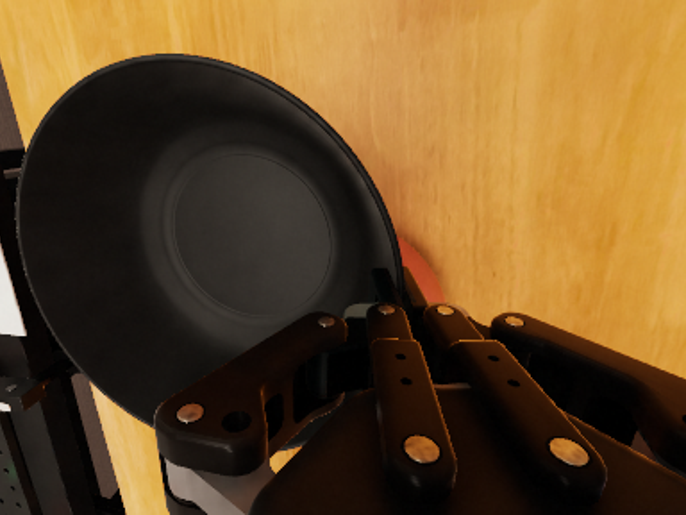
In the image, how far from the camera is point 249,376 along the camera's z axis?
9.5 centimetres

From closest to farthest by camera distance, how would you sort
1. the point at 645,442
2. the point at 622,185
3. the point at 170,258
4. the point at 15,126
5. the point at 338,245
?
1. the point at 645,442
2. the point at 338,245
3. the point at 170,258
4. the point at 622,185
5. the point at 15,126

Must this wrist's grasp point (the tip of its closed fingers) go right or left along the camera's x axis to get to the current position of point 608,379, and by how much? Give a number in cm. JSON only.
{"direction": "right", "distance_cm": 4.5}

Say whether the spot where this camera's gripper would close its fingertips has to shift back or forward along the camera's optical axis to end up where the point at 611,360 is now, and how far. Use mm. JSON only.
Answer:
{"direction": "back", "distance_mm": 65}

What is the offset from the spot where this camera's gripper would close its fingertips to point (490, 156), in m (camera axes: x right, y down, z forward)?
(0.071, -0.074, 0.089)

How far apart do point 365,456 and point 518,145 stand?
0.753ft

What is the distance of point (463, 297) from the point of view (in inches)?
11.61

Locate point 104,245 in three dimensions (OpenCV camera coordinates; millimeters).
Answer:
(-125, -6, 210)

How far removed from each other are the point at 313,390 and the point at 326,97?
0.203 meters

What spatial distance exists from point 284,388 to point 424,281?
179 millimetres

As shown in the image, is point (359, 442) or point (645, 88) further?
point (645, 88)

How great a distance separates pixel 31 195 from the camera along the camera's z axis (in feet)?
0.555

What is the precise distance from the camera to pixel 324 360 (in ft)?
0.388

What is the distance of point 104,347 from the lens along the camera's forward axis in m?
0.204

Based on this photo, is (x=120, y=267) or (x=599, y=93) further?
(x=599, y=93)

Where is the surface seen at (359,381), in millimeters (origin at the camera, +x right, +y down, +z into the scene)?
(5, 37, 125)

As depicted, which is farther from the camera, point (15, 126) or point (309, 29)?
point (15, 126)

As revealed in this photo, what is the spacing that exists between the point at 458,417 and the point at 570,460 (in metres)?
0.022

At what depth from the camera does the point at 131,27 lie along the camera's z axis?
0.276 m

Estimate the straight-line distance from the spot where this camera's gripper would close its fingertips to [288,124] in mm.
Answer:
82

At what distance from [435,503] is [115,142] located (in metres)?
0.189

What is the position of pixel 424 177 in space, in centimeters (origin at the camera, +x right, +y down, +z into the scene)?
(5.1, -5.1, 27.4)

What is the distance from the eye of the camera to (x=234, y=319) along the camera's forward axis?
0.777 ft

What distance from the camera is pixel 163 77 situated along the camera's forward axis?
15.1 centimetres

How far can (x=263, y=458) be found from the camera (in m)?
0.083

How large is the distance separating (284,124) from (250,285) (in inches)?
3.55

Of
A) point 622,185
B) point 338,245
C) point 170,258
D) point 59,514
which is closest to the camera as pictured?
point 338,245
